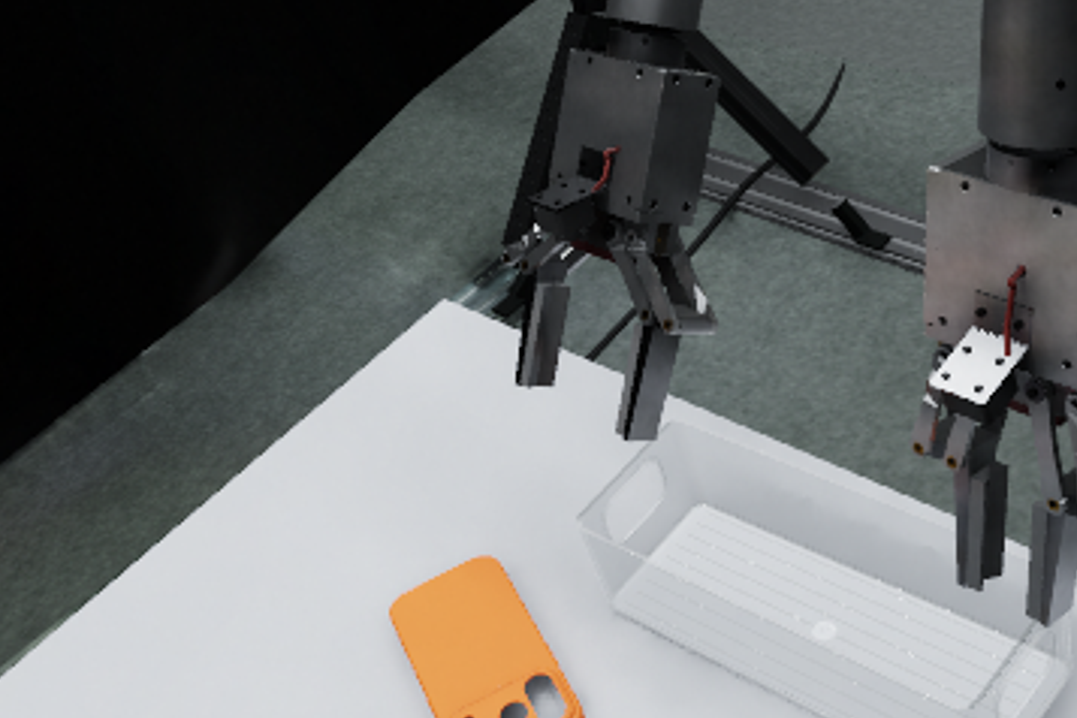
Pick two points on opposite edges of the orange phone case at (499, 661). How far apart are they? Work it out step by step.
Real size ≈ 7.7 cm
Opposite edges: (425, 699), (545, 639)
Size in the image = √((545 - 425)² + (699 - 639)²) = 134 px
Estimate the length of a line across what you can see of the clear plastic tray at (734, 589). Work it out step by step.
Real size ≈ 26.9 cm
Opposite edges: (609, 479), (1052, 701)
Size in the image = √((1052 - 609)² + (701 - 479)²) = 496 px
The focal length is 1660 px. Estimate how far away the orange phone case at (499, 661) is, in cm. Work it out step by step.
Distance = focal length × real size / size in the image = 1660 × 7.7 / 134 = 95.4 cm
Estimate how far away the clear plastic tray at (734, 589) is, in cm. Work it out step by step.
Distance = focal length × real size / size in the image = 1660 × 26.9 / 496 = 90.0 cm
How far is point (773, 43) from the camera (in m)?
2.685
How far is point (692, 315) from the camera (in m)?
0.859
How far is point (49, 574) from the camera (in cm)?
215.9
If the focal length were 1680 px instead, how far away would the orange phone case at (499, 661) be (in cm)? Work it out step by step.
Distance = focal length × real size / size in the image = 1680 × 7.7 / 134 = 96.5 cm
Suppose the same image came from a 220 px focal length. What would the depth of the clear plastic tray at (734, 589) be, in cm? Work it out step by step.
Distance = focal length × real size / size in the image = 220 × 26.9 / 496 = 11.9 cm
